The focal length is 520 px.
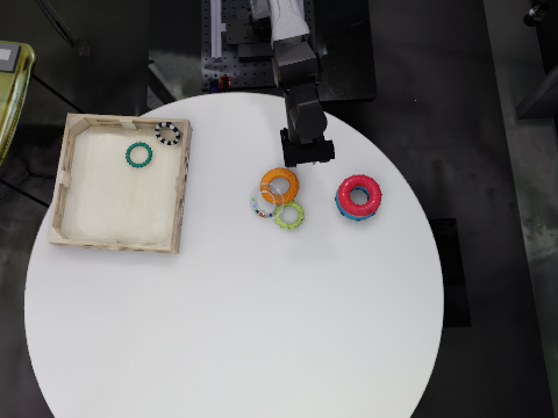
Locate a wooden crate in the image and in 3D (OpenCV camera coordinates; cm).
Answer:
(143, 213), at (-30.6, 0.9, 117.1)

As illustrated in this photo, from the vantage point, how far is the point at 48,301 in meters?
1.13

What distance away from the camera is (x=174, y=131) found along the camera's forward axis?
117.0 centimetres

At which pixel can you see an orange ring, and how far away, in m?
(290, 178), 1.161 m

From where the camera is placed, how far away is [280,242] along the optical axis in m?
1.16

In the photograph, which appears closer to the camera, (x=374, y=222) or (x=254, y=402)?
(x=254, y=402)

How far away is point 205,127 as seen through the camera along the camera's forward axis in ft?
4.01

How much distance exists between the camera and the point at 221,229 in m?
1.17

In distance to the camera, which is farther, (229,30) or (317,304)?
(229,30)

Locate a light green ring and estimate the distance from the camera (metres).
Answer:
[283,224], 1.153 metres

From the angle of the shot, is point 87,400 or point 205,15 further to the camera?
point 205,15

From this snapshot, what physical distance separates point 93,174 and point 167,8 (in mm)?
546

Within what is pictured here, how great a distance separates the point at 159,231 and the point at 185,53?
52.4cm

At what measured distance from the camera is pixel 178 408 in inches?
42.32

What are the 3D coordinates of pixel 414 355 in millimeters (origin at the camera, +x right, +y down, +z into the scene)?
(281, 305, 1099)

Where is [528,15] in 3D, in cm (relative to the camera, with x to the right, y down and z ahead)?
(46.1, -35.8, 98.9)

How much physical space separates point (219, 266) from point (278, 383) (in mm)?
276

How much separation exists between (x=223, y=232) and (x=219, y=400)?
13.89 inches

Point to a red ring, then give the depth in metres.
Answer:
(345, 197), 1.125 metres

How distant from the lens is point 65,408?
3.526ft

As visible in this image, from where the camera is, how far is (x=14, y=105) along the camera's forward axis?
5.223 feet
